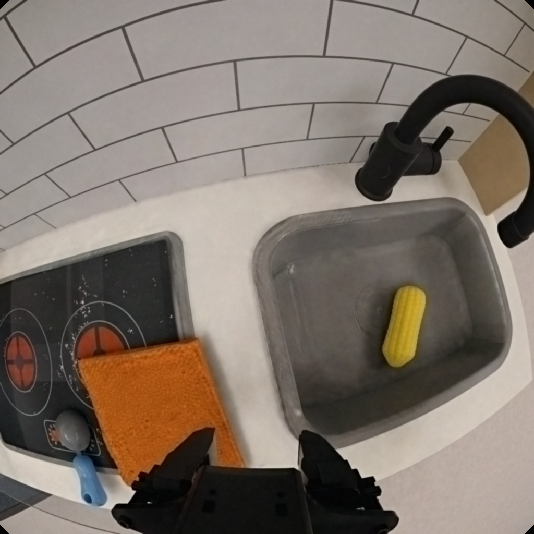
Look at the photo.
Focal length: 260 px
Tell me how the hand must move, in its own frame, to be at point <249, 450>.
0.7 cm left / 3.1 cm down / 3.7 cm forward.
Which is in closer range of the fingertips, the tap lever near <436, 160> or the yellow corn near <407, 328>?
The yellow corn.
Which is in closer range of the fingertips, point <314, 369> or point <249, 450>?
Point <249, 450>.
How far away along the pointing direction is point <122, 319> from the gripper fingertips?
Roughly 4.9 cm.
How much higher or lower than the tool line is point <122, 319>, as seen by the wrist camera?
6.1 cm up.
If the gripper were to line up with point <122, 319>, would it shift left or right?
Left.
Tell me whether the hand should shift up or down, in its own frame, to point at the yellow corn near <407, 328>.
Up.
